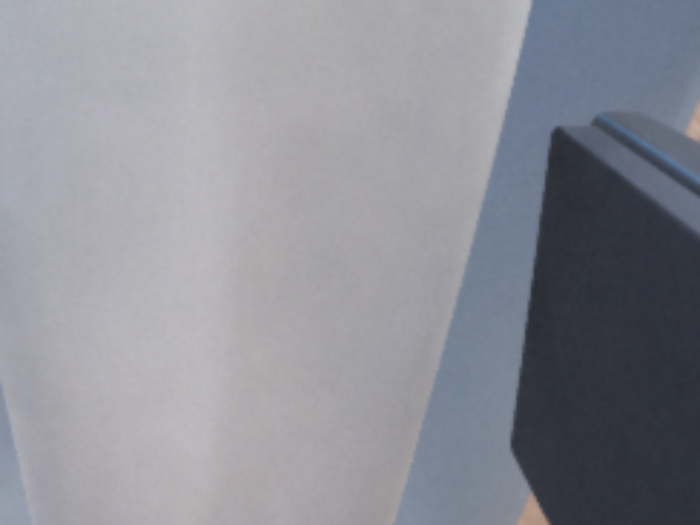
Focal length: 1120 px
please estimate depth for the spot at (271, 282)
(A) 65 mm (B) 24 mm (C) 39 mm
-> (A) 65 mm
please estimate depth for the spot at (207, 291)
(A) 37 mm (B) 65 mm
-> (B) 65 mm
please estimate depth for the spot at (256, 380)
(A) 34 mm (B) 71 mm
-> (B) 71 mm
